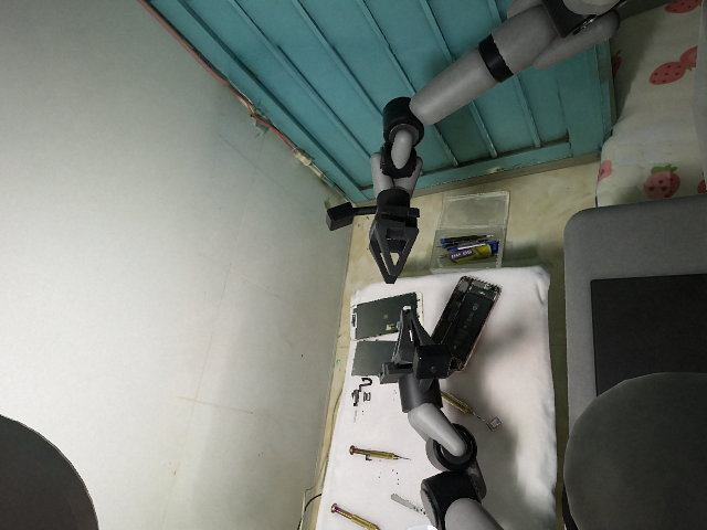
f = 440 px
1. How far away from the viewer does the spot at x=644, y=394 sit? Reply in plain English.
The estimated depth of the spot at x=644, y=394 from the camera is 5.9 inches.
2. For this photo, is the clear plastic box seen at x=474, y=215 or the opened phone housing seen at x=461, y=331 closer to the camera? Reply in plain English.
Comparing the clear plastic box seen at x=474, y=215 with the opened phone housing seen at x=461, y=331, the nearer to the camera is the opened phone housing.
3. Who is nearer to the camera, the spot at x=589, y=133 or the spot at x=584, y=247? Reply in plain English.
Checking the spot at x=589, y=133 against the spot at x=584, y=247, the one with less depth is the spot at x=584, y=247.
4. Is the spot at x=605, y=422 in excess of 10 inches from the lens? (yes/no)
no
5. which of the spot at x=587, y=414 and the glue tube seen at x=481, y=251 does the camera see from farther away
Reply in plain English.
Between the spot at x=587, y=414 and the glue tube seen at x=481, y=251, the object deeper in the scene is the glue tube seen at x=481, y=251.
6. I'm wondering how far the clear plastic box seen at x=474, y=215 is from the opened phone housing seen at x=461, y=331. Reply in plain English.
Between the opened phone housing seen at x=461, y=331 and the clear plastic box seen at x=474, y=215, the distance is 18.0 inches.
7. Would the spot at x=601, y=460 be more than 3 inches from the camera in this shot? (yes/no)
yes
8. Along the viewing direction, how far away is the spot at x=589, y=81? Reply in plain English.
The estimated depth of the spot at x=589, y=81 from the camera is 32.5 inches.
